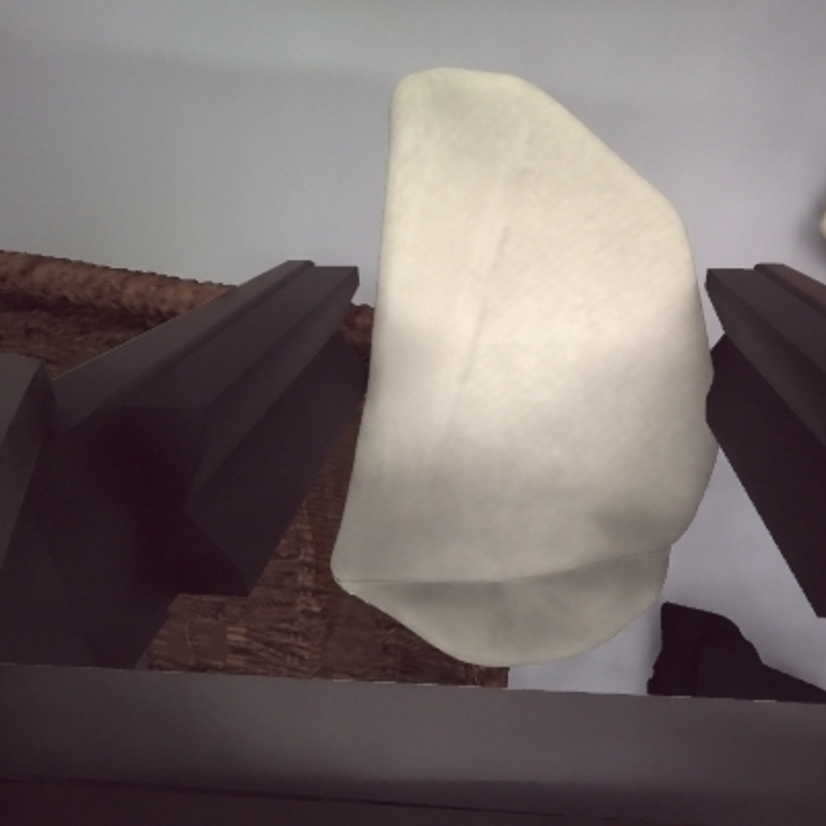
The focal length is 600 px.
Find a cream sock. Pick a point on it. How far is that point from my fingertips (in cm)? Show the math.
Where the fingertips would meet: pixel (528, 320), depth ≈ 10.8 cm
Cream sock: pixel (548, 449), depth ≈ 9.6 cm
Forward = object depth - fingertip depth = 9.6 - 10.8 = -1.2 cm
Right of the fingertips ≈ 0.2 cm
Down from the fingertips ≈ 2.2 cm
Straight-line distance = √(forward² + right² + down²) = √((-1.2)² + 0.2² + 2.2²) = 2.5 cm
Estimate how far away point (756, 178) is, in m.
0.24
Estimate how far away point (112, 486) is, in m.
0.05
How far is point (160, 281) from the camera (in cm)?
14.8
